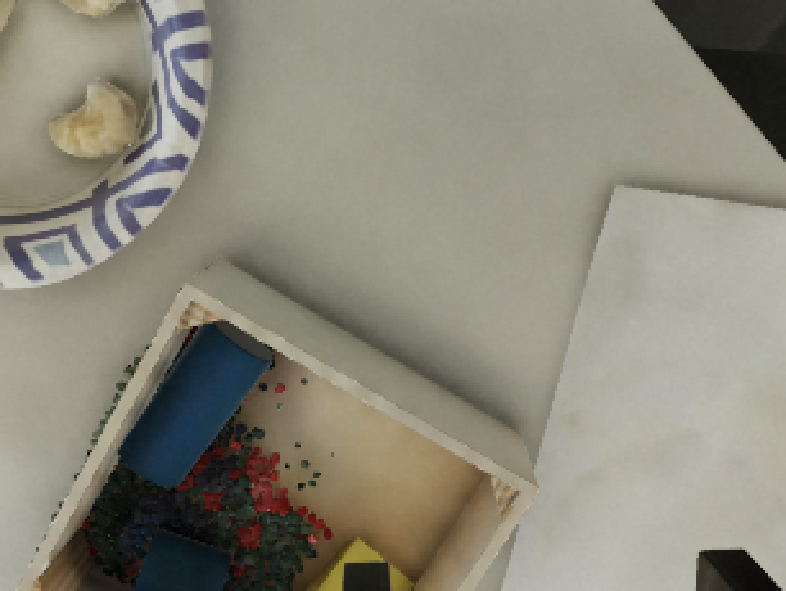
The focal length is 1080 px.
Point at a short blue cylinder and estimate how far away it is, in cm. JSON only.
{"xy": [165, 576], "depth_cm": 39.0}
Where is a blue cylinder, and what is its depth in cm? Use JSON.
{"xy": [168, 435], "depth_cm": 37.8}
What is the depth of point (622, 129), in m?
0.38
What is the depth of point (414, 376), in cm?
39.5
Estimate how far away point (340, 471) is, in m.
0.41
